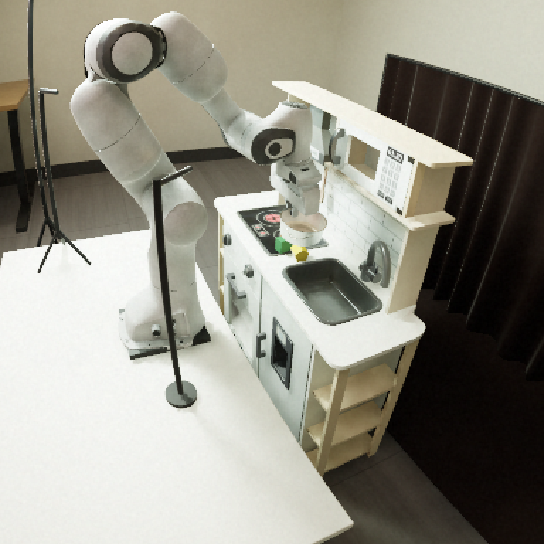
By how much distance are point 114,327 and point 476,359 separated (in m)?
1.371

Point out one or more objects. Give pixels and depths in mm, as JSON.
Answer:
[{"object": "microwave door", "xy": [371, 166], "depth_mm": 870}, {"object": "pot", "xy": [301, 223], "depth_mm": 1106}]

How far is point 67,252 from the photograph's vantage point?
1266 mm

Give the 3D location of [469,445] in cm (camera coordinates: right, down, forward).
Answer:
(63.7, 61.0, 122.9)

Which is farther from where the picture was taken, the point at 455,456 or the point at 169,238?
the point at 455,456

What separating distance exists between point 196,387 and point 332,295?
0.434 meters

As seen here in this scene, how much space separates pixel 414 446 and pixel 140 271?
1.019 metres

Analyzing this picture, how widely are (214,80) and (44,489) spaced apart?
0.831 m

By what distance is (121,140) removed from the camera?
67.6 centimetres

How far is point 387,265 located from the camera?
3.023ft

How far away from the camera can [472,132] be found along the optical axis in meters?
1.488

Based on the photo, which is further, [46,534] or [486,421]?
[486,421]

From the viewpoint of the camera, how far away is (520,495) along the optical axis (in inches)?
41.16

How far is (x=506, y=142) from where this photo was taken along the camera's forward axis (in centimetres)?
133.3

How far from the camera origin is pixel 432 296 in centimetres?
188.6

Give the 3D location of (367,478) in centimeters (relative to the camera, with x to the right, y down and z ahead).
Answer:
(26.5, 63.9, 116.1)

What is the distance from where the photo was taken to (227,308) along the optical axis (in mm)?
1511

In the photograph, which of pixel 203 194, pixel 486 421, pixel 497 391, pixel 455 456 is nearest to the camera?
pixel 455 456
